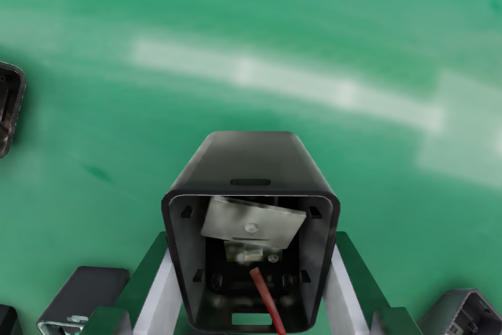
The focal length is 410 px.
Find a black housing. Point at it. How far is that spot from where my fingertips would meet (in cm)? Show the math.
Where the fingertips would meet: at (252, 260), depth ~ 12.6 cm
Black housing: at (261, 194), depth ~ 8.9 cm
Ahead = object depth - fingertip depth = 8.9 - 12.6 = -3.7 cm
Right of the fingertips ~ 0.2 cm
Down from the fingertips ~ -2.1 cm
Total distance = sqrt(ahead**2 + right**2 + down**2) = sqrt((-3.7)**2 + 0.2**2 + (-2.1)**2) = 4.3 cm
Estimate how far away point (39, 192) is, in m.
0.174
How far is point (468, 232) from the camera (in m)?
0.184
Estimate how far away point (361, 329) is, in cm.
7.9
